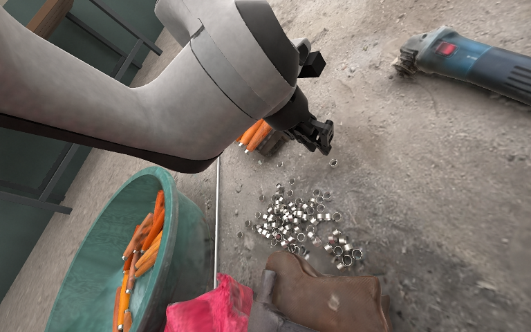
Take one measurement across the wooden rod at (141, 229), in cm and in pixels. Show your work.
Real size ~ 17.9 cm
Edges: (123, 258), (152, 213)
Size in the image = sqrt((152 - 123)**2 + (258 - 213)**2) = 54 px
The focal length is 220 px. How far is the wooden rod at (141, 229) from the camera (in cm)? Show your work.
Depth = focal length * real size / size in the image = 220 * 17.9 / 54 = 72.9 cm
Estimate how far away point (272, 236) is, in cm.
49.7
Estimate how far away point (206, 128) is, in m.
0.198
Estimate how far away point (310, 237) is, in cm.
43.4
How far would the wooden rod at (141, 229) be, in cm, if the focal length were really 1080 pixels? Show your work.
Depth = focal length * real size / size in the image = 1080 * 17.9 / 54 = 358.0 cm
